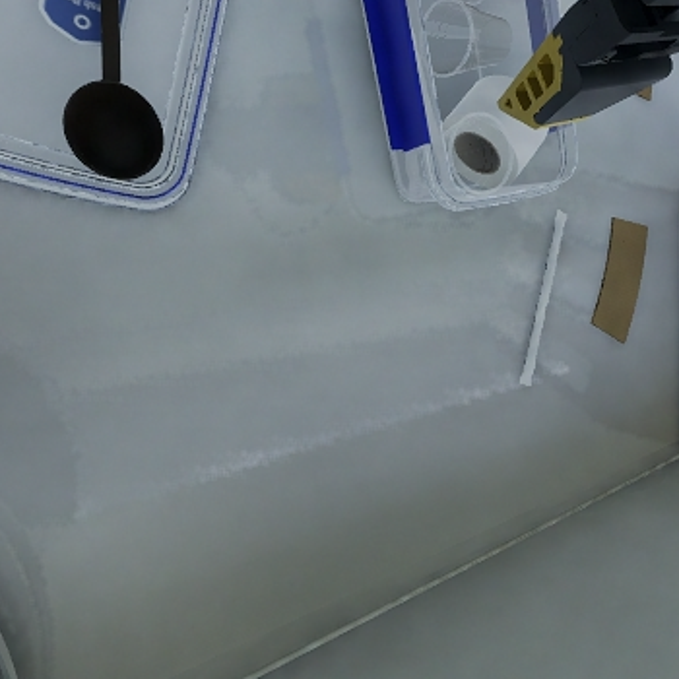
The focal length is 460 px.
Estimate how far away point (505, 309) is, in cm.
38.7
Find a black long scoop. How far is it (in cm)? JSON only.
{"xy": [107, 105], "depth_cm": 22.7}
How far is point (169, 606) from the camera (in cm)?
26.9
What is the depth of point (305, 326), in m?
0.302
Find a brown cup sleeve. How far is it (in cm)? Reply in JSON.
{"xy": [614, 297], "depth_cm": 45.3}
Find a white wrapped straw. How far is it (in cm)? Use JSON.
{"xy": [555, 237], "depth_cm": 40.6}
